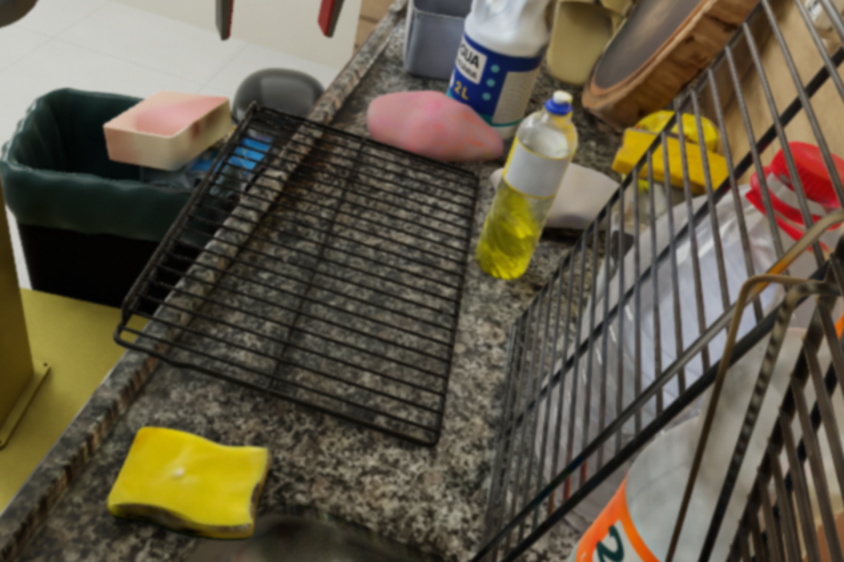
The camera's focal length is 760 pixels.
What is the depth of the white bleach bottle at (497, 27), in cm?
97.8
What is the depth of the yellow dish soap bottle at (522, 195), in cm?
76.0
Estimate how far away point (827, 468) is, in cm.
35.5
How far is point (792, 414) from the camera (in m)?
0.325
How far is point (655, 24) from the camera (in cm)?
101.4
